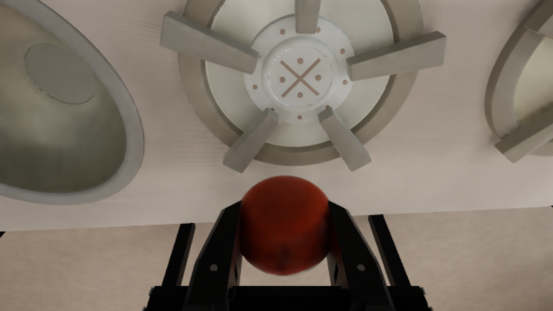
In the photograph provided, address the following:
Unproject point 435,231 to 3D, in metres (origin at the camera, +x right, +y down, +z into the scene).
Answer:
(0.708, 0.341, 1.248)

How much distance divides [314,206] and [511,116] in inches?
5.52

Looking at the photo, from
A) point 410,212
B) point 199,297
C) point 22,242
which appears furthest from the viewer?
point 22,242

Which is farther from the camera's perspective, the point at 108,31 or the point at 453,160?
the point at 453,160

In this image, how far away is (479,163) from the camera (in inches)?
7.92

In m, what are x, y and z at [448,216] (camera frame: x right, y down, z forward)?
(0.725, 0.257, 1.181)

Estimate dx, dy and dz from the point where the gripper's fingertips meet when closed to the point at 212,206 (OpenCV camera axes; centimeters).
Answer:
(-5.5, 1.0, 8.4)

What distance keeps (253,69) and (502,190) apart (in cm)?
21.7

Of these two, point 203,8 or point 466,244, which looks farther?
point 466,244

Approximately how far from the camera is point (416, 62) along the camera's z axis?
0.446ft

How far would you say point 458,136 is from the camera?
18.6cm

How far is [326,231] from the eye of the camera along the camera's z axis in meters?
0.124

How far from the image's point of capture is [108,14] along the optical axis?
13.7 centimetres

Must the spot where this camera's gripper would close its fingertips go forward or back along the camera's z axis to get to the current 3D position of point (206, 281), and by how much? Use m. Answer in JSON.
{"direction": "back", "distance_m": 0.044}

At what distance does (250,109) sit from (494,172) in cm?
18.6

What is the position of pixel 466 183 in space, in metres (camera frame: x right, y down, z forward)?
(0.145, 0.021, 0.214)

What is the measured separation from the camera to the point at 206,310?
0.090 meters

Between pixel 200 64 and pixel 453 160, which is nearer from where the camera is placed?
pixel 200 64

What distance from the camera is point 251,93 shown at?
0.156 m

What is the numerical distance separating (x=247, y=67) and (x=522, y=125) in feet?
0.587

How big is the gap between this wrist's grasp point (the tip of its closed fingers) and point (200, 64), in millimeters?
91

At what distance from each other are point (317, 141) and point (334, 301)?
0.346 feet

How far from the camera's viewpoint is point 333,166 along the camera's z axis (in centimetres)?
20.0

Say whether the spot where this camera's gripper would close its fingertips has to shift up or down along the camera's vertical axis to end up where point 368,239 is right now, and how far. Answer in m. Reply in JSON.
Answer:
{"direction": "down", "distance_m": 0.353}

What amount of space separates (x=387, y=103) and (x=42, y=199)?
25.7 centimetres

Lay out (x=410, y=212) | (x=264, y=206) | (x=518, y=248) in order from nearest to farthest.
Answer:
1. (x=264, y=206)
2. (x=410, y=212)
3. (x=518, y=248)

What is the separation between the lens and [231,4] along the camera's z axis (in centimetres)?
13.4
